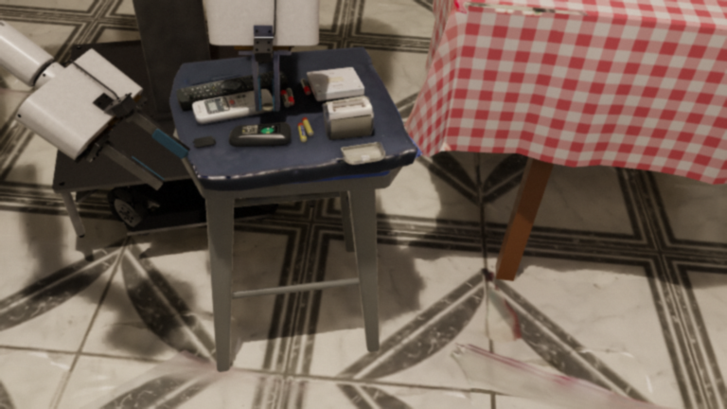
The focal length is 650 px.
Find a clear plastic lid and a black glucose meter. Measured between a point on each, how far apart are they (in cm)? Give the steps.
Clear plastic lid: at (359, 154), depth ≈ 100.4 cm
Black glucose meter: at (280, 134), depth ≈ 101.6 cm
Offset across the image ≈ 12.7 cm
Depth offset = 101.6 − 100.4 = 1.2 cm
Total distance = √(offset across the image² + depth offset²) = √(12.7² + 1.2²) = 12.8 cm
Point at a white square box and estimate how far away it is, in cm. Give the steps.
Pixel: (330, 83)
Edges: (310, 87), (360, 80)
Size in the image = √((360 − 310)² + (87 − 80)²) = 50 px
Actual size ≈ 8.7 cm
Depth = focal length × actual size / size in the image = 650 × 8.7 / 50 = 113.1 cm
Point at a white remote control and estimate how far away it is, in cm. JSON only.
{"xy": [242, 101], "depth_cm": 108.6}
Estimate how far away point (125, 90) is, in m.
0.920
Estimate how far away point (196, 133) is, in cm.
105.3
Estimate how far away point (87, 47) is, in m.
1.735
